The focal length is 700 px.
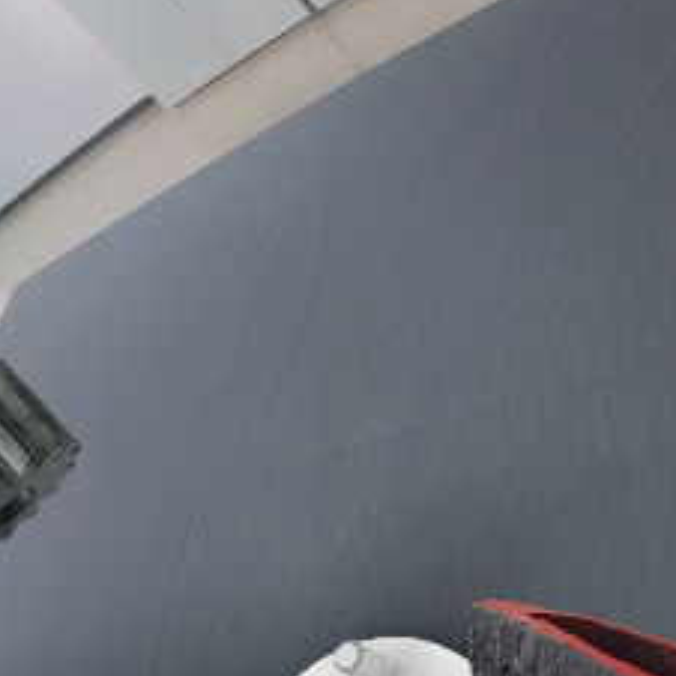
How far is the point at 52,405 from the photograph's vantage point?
0.67 m

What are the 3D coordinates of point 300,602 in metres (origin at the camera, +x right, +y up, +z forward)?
(-0.017, -0.140, 0.351)

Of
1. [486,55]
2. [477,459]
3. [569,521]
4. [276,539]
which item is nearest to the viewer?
[569,521]

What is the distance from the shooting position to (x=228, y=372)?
1.701 feet

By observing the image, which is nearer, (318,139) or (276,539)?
(276,539)

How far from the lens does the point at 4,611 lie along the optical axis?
19.66 inches

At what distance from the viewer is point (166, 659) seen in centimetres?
37.6

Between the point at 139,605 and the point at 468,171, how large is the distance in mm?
372

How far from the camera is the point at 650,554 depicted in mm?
261

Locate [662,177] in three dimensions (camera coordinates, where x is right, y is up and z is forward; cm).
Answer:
(19.1, 8.9, 37.1)

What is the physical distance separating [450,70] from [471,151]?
0.439 feet

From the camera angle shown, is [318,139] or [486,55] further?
[318,139]

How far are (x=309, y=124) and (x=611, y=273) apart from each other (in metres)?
0.42

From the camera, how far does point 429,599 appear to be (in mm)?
311

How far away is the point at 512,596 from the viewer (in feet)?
0.94

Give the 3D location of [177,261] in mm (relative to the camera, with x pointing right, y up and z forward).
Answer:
(-161, 77, 689)

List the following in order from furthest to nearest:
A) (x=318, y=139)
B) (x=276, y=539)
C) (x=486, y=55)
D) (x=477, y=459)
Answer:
(x=318, y=139), (x=486, y=55), (x=276, y=539), (x=477, y=459)

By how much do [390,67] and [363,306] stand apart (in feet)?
1.04

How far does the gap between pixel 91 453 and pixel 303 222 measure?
0.27 m

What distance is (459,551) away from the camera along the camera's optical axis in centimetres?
31.8

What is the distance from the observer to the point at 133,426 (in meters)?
0.55

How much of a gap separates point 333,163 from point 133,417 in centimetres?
28.4

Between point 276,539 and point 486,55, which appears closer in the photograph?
point 276,539
